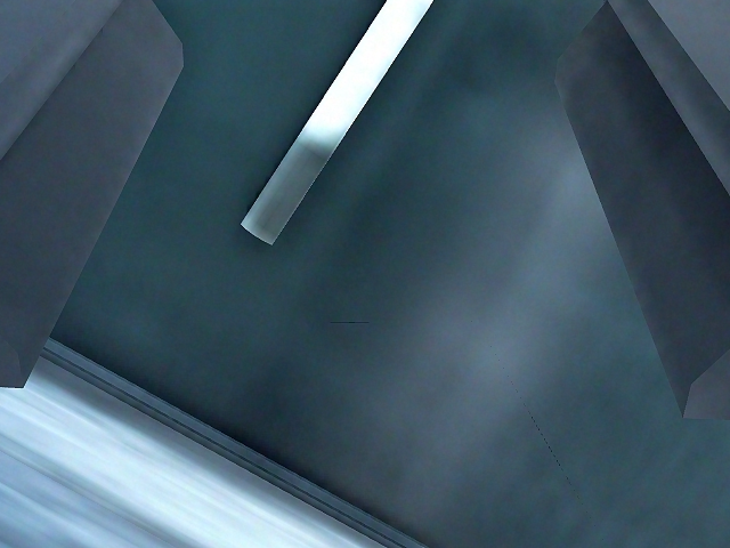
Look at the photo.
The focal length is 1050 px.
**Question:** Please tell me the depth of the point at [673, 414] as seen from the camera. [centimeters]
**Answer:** 14.0

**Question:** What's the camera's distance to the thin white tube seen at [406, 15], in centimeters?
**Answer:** 12.9

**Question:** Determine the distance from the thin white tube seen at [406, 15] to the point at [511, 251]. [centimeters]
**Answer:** 3.3

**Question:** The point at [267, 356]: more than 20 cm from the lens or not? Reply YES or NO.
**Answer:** NO

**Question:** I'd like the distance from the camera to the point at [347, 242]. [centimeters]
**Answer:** 13.8

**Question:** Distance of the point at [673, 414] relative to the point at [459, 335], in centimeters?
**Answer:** 3.0

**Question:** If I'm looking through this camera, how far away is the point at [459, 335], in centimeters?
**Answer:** 13.9

